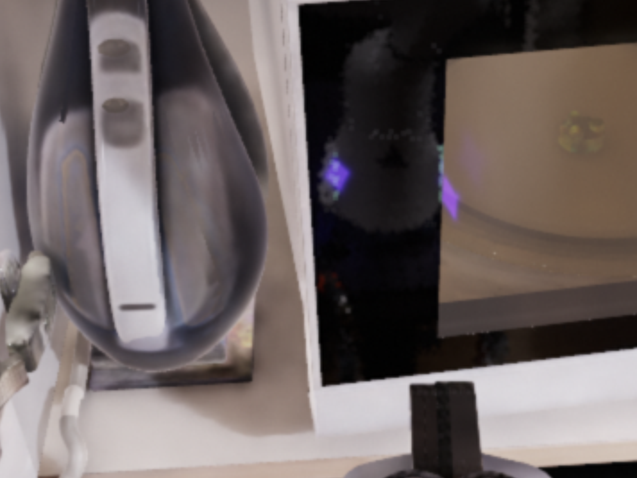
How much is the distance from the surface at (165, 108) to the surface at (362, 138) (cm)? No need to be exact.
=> The straight-line distance between the surface at (165, 108) and the surface at (362, 138) is 13 cm.
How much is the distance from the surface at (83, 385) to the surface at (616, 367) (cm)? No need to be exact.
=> The straight-line distance between the surface at (83, 385) and the surface at (616, 367) is 29 cm.
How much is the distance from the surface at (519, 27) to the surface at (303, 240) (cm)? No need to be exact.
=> The straight-line distance between the surface at (519, 27) and the surface at (303, 240) is 13 cm.
